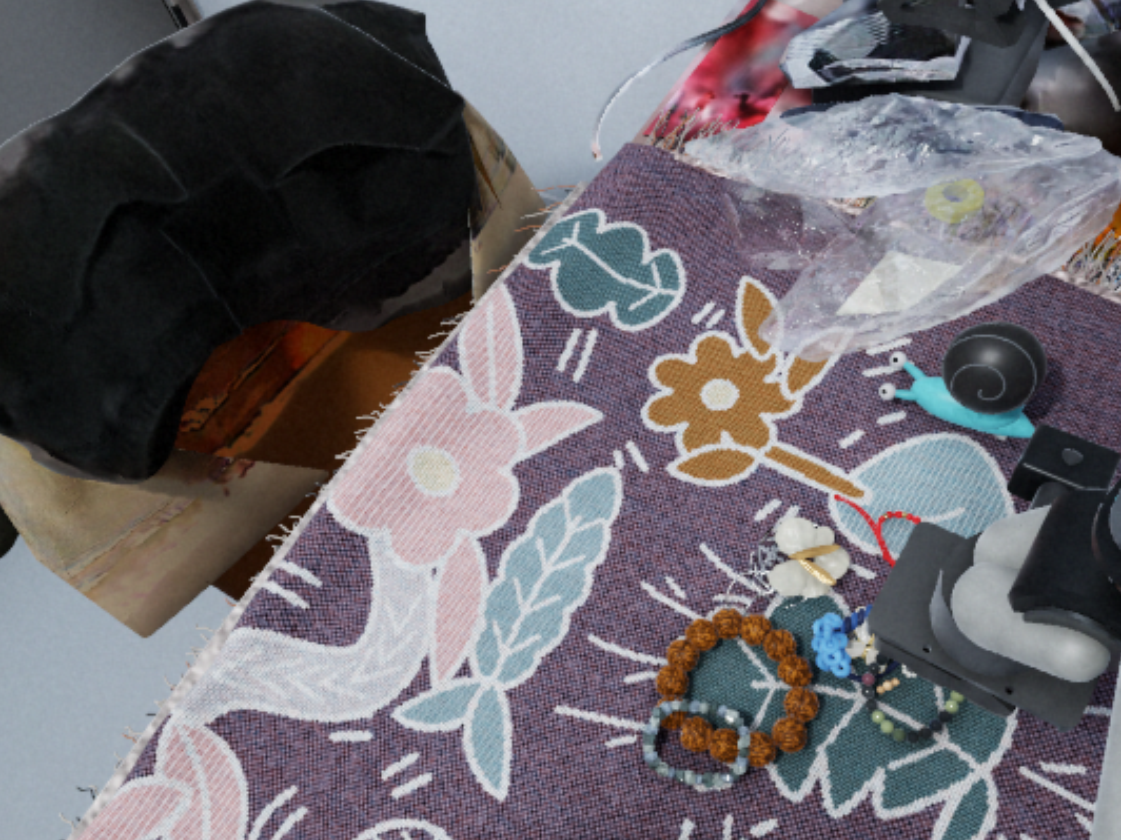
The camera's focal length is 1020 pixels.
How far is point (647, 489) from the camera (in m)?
0.722
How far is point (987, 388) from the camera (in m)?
0.638
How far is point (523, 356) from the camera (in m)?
0.790
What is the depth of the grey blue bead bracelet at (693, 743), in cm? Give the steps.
Real size ≈ 6.4 cm
Edge pixels: (642, 735), (749, 753)
Size in pixels = √((749 - 642)² + (753 - 735)²) = 109 px
Depth = focal length · real size / size in pixels = 1020 · 6.4 / 109 = 59.9 cm
